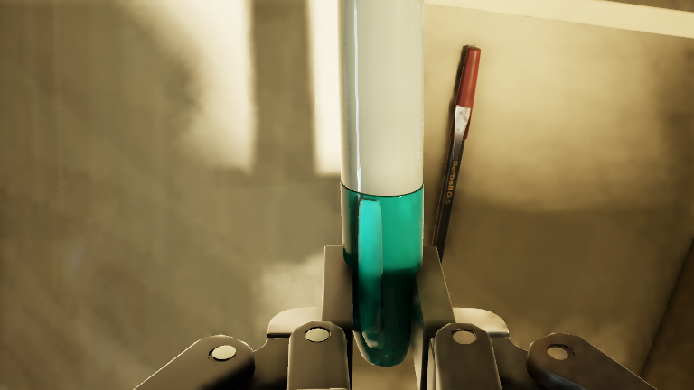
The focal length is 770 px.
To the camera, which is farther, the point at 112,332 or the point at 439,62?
the point at 439,62

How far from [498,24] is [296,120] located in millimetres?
250

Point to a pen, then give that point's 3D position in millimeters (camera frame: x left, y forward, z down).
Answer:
(466, 83), at (-70, 448, -65)

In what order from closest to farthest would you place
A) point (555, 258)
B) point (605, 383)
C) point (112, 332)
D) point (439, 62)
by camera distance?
point (605, 383) < point (112, 332) < point (439, 62) < point (555, 258)

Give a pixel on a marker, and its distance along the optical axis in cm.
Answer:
(390, 208), 17.6 cm

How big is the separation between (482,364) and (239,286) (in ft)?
0.402

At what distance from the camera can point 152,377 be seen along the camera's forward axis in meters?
0.146

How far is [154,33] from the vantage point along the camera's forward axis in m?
0.216

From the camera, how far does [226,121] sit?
9.03 inches

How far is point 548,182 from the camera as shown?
49.5cm

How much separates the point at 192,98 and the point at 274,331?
8.7 centimetres

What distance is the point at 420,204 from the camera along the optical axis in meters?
0.179

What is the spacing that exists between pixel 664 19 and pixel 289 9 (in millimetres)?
162

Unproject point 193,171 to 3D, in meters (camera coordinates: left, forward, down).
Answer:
(0.047, 0.236, -0.007)

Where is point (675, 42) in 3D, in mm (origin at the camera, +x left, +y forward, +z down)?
(-196, 459, -91)

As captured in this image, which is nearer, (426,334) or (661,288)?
(426,334)

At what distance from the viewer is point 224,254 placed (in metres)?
0.250

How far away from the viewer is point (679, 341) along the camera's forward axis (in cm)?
52.7

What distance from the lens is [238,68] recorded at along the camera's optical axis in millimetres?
222
